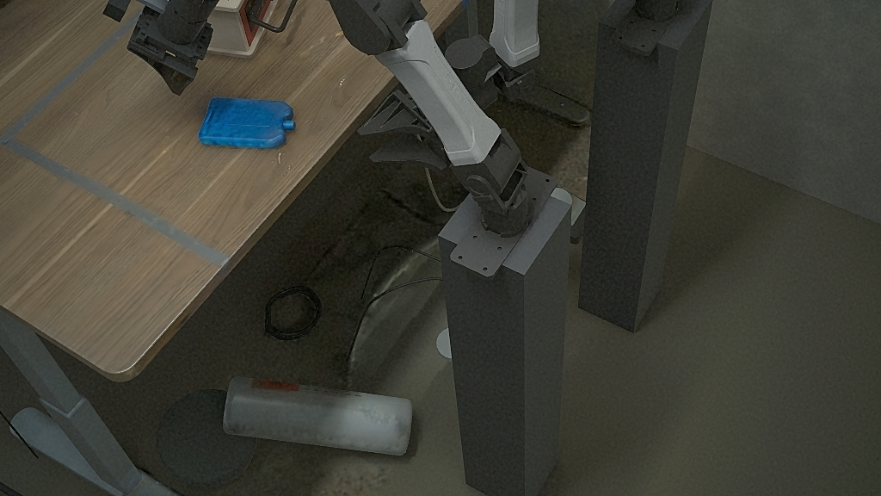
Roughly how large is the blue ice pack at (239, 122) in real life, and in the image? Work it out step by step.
Real span ≈ 14.4 cm
Edges: (203, 120), (295, 126)
Span in pixels = √((295 - 203)² + (126 - 120)²) = 92 px
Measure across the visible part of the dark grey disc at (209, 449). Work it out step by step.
Real span ≈ 20.9 cm
Edges: (177, 400), (230, 481)
Span in pixels = √((230 - 177)² + (481 - 400)²) = 97 px
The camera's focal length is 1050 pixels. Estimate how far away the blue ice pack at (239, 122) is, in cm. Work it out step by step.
Depth = focal length · real span / span in pixels = 1050 · 14.4 / 92 = 164.3 cm
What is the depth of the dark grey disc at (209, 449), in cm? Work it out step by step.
Depth = focal length · real span / span in pixels = 1050 · 20.9 / 97 = 226.2 cm
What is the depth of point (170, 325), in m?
1.435
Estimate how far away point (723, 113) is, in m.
2.537
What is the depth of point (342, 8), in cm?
124.3
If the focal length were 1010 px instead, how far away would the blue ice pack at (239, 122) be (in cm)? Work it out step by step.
Depth = focal length · real span / span in pixels = 1010 · 14.4 / 92 = 158.1 cm
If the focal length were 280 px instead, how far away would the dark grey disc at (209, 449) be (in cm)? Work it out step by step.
Depth = focal length · real span / span in pixels = 280 · 20.9 / 97 = 60.3 cm
